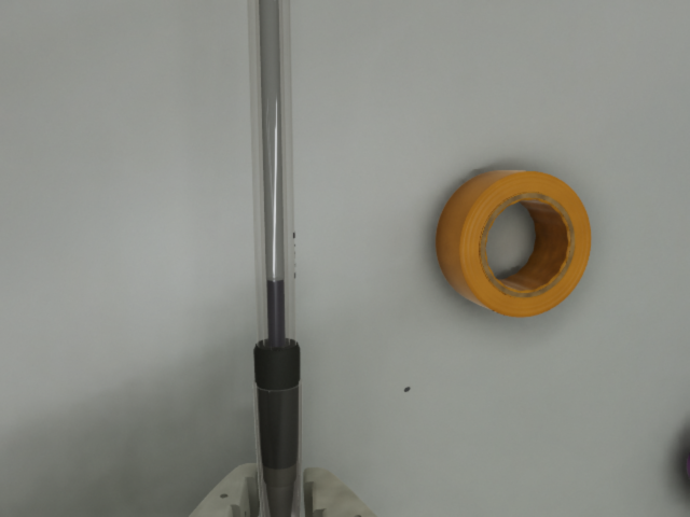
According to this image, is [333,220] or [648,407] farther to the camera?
[648,407]

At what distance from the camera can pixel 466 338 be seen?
0.21 m

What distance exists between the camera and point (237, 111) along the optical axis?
0.18 metres

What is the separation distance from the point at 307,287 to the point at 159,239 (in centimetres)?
4.3

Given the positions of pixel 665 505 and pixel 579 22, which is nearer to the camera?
pixel 579 22

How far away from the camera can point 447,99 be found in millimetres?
194

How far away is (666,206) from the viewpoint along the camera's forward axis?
220 mm

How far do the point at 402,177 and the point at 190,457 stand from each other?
100 mm

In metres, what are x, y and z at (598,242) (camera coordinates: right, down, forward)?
(0.082, -0.005, 0.215)

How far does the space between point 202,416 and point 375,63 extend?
0.11 m

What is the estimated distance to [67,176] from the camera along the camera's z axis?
17.0cm

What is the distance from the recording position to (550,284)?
19.1cm

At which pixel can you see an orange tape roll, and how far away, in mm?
(458, 215), 186 mm

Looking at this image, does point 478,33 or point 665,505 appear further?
point 665,505

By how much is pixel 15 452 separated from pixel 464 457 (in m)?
0.13

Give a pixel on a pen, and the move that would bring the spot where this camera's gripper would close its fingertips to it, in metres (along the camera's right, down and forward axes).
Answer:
(270, 273), offset (-0.009, -0.048, -0.022)

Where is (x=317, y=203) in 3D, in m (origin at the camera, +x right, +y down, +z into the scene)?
(-0.008, -0.016, 0.188)

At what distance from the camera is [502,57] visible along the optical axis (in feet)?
0.65

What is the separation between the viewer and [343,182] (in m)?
0.19
